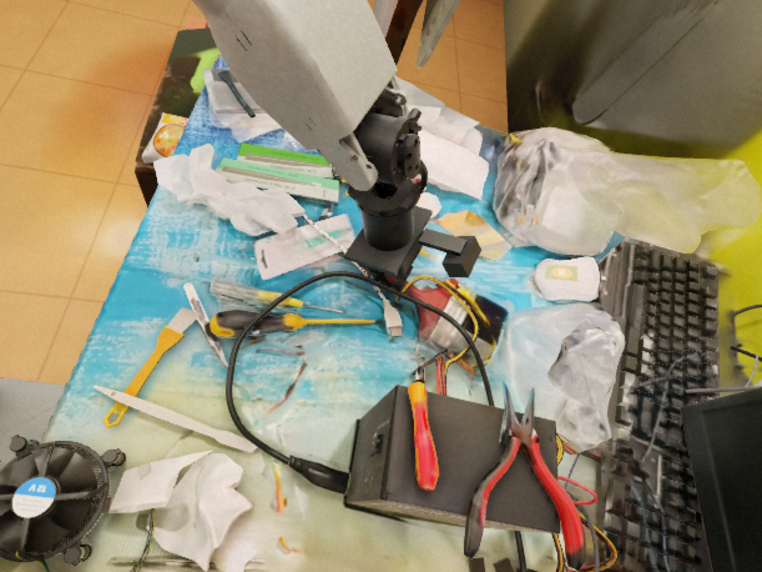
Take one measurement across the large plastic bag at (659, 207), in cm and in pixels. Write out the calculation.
Physical span ≈ 38.2 cm
Opposite edges: (496, 180), (754, 224)
Apparent span = √((754 - 496)² + (224 - 180)²) = 262 px
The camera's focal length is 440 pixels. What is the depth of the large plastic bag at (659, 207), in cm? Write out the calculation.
Depth = focal length × physical span / apparent span = 440 × 38.2 / 262 = 64.2 cm
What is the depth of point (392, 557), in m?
0.446
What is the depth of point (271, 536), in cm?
43.0
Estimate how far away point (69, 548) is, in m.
0.358
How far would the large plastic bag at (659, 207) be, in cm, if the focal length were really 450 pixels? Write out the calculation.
Depth = focal length × physical span / apparent span = 450 × 38.2 / 262 = 65.6 cm
